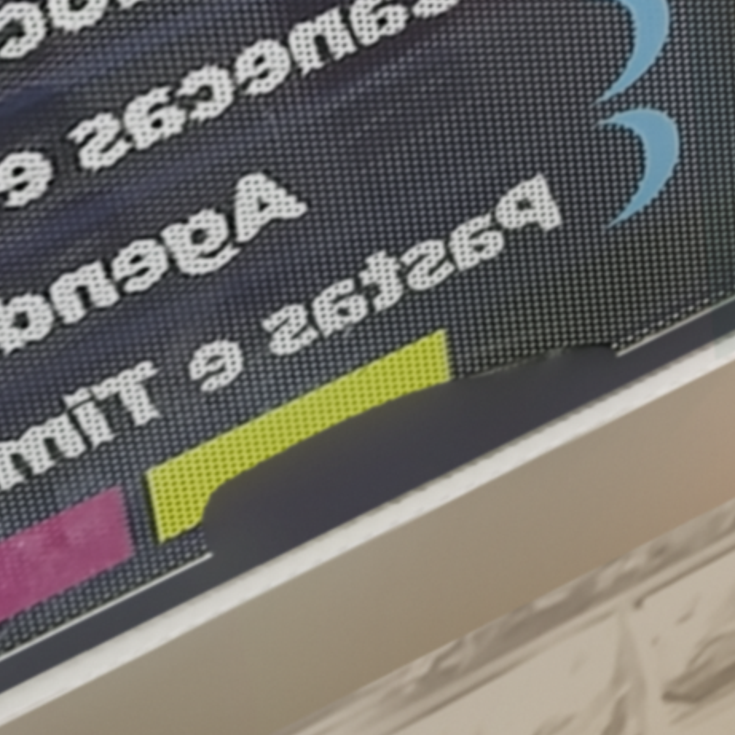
- depth reading for the point at <566, 731> (meters): 1.4
- lens-to-point at <345, 723> distance (meters): 1.4
- the point at <428, 689> camera depth (meters): 1.4
- the point at <727, 640> to the point at <428, 689> dist (meters): 0.1
